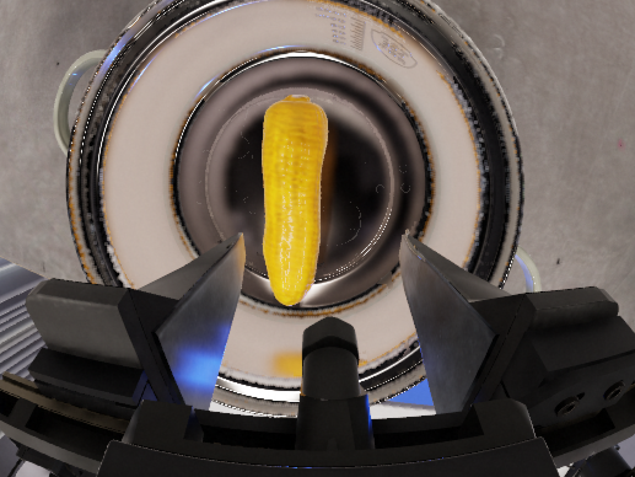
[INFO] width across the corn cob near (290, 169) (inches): 1.3
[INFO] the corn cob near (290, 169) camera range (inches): 7.7
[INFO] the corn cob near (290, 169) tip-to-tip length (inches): 5.0
